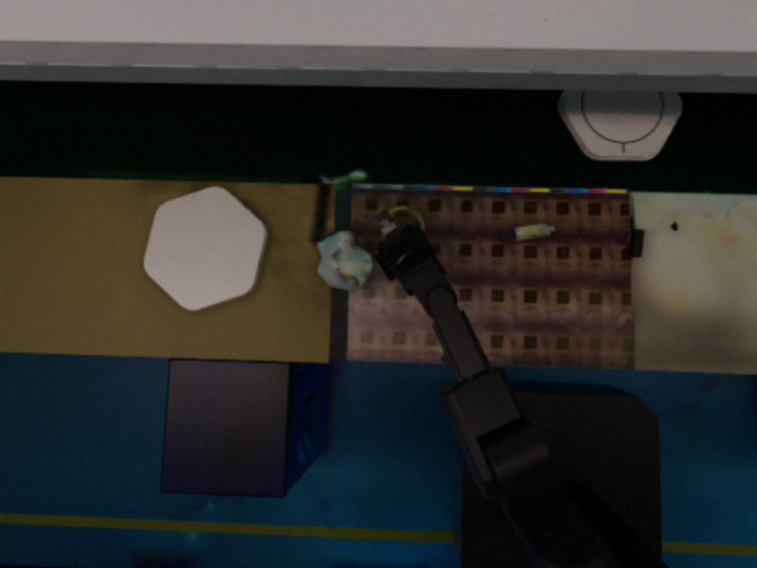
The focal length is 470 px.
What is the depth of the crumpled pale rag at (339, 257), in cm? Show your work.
Physical span ≈ 12.5 cm
Edge pixels: (324, 237), (361, 286)
Apparent span = √((361 - 324)² + (286 - 237)²) = 61 px
Depth = focal length · physical span / apparent span = 470 · 12.5 / 61 = 96.3 cm
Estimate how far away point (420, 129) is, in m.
1.037
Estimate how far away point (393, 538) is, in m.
1.700
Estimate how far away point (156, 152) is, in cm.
104.7
